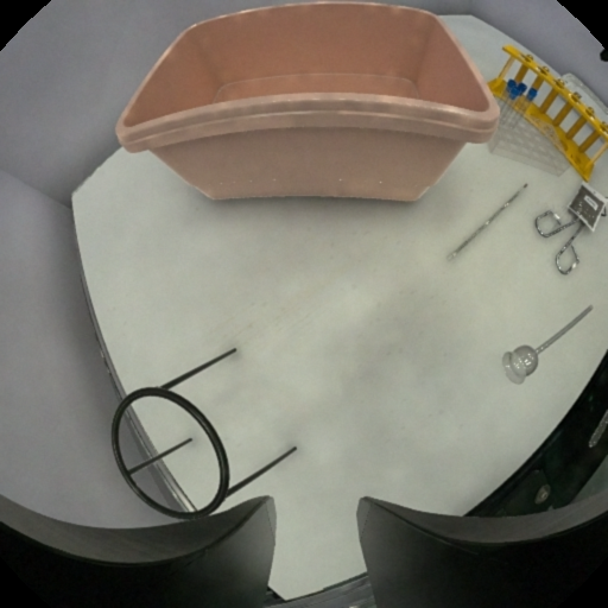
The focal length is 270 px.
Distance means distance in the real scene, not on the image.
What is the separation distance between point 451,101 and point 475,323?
0.209 m

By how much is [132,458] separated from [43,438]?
120 mm

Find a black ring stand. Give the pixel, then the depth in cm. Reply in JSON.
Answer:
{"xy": [137, 489], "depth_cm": 11.7}

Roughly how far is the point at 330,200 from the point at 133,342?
0.892 ft

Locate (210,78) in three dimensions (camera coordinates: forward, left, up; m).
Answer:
(0.248, 0.118, 0.285)

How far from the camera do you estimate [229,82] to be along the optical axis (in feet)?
0.885

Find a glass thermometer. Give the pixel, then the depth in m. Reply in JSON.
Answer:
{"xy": [481, 229], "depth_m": 0.239}

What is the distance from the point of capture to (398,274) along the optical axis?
0.815ft

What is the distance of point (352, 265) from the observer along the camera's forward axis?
25.5cm

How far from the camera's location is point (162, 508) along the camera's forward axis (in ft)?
0.372

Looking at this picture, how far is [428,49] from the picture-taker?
18.0 centimetres

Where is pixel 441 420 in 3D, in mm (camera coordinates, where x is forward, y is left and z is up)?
(219, -130, -111)

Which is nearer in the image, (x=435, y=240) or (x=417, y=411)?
(x=417, y=411)

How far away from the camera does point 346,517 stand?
8.34 inches

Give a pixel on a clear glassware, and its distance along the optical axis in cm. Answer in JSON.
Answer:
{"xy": [526, 366], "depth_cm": 18.9}

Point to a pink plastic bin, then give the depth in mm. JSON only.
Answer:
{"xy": [247, 100], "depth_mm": 129}

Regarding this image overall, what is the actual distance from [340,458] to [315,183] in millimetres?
259

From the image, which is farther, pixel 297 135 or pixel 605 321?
pixel 605 321

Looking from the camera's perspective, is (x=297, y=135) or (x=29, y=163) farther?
(x=29, y=163)

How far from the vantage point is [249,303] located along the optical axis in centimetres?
26.1

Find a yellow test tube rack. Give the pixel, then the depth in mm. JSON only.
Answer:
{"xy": [500, 84], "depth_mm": 275}

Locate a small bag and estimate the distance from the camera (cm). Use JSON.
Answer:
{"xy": [590, 201], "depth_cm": 21.2}

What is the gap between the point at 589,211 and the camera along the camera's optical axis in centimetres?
21.0
